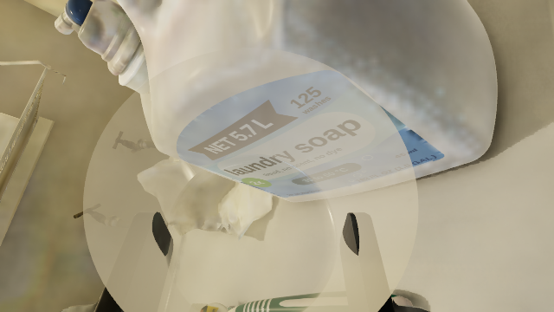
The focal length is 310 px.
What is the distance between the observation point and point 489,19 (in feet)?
0.81

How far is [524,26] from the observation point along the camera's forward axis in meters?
0.22

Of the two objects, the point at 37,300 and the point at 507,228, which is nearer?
the point at 507,228

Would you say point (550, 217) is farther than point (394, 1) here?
Yes

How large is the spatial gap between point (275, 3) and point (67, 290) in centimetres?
86.5

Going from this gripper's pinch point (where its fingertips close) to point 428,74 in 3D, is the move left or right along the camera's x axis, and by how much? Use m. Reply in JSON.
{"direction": "right", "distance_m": 0.087}

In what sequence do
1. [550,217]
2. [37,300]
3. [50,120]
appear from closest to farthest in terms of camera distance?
1. [550,217]
2. [37,300]
3. [50,120]

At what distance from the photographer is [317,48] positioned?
0.453ft

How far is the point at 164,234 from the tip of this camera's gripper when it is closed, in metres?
0.03

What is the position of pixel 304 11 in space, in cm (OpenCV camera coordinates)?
(1.1, -6.0, 12.9)

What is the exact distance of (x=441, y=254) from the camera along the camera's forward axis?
216 millimetres

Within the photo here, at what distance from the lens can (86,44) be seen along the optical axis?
0.22m

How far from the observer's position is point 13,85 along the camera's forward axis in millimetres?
731

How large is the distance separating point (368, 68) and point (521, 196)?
13.3 cm

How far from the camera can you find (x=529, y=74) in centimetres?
21.1

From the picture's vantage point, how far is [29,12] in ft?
2.55

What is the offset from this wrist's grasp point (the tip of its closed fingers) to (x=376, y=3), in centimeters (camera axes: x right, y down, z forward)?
(5.3, -8.9, 3.7)

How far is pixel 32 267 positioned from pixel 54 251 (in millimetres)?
48

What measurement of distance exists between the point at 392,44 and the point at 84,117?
0.87 m

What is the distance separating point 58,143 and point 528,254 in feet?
2.97

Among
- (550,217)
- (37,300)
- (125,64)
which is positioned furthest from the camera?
(37,300)

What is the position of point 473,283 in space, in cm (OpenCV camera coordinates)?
(12.3, 8.0, 19.6)

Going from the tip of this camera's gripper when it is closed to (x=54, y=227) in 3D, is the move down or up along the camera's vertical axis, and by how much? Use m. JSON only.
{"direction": "down", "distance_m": 0.148}

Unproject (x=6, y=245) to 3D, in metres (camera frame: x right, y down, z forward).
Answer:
(-0.587, 0.194, 0.677)

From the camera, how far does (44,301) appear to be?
2.302ft

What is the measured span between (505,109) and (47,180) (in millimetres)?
884
